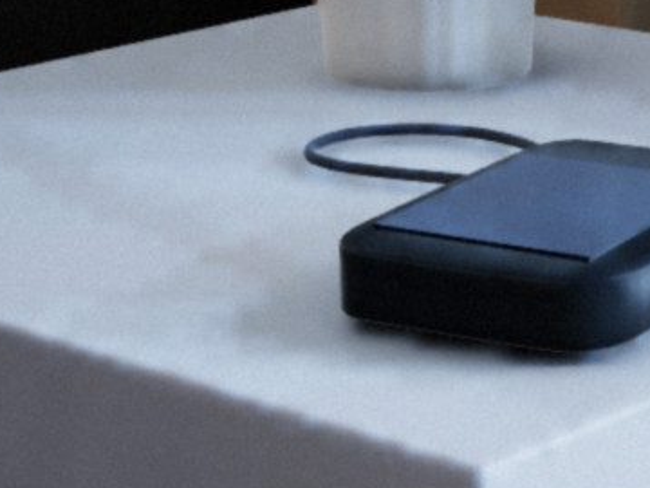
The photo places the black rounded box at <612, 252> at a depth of 55 centimeters.
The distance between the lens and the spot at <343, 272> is 56 centimeters.
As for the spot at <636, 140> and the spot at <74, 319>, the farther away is the spot at <636, 140>.
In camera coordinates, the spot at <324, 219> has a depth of 65 centimeters.
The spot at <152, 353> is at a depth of 55 centimeters.
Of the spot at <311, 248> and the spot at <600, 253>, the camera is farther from the spot at <311, 248>.
